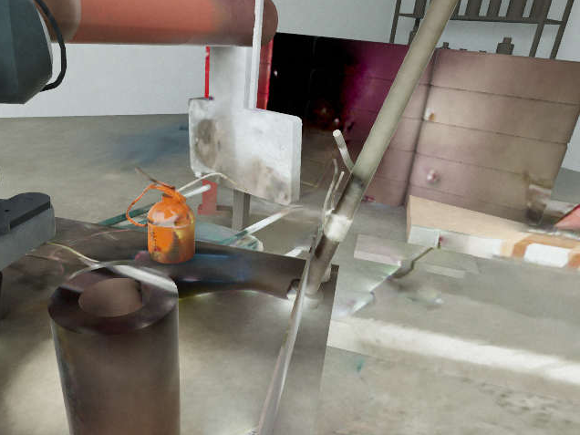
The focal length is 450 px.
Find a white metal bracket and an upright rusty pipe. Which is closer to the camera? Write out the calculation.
White metal bracket: at (270, 155), depth ~ 117.4 cm
Upright rusty pipe: at (109, 422), depth ~ 19.5 cm
Comparison: 19.5 < 117.4
Answer: upright rusty pipe
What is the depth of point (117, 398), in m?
0.190
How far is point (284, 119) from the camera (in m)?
1.118
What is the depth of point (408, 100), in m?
0.496
